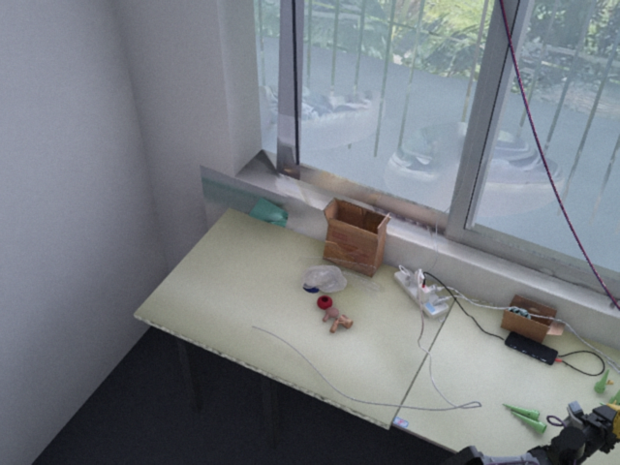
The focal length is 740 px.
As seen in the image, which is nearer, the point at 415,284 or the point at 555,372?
the point at 555,372

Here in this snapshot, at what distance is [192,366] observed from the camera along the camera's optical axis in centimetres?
275.2

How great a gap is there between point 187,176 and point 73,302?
2.046 feet

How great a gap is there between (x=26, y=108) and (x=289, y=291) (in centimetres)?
99.0

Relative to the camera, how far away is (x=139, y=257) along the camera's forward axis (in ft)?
9.87

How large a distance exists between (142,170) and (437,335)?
128.5cm

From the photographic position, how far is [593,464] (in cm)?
200.4

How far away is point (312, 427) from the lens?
2917 mm

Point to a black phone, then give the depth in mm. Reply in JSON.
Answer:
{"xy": [534, 353], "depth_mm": 2257}

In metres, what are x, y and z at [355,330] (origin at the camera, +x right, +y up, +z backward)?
(0.143, -0.311, -2.331)

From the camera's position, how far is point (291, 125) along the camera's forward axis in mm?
2479

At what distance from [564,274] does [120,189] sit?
62.37 inches

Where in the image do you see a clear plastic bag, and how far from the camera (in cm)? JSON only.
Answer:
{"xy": [325, 277], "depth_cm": 241.8}

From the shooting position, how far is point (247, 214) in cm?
271.6

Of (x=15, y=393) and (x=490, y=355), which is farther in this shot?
(x=15, y=393)

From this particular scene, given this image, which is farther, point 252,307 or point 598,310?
point 252,307

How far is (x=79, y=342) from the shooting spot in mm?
2826

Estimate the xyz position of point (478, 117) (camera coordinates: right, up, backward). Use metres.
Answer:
(0.467, 0.319, -2.049)

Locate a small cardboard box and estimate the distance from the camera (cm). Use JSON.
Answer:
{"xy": [525, 325], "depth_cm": 227.8}

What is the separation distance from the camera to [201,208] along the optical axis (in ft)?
9.36
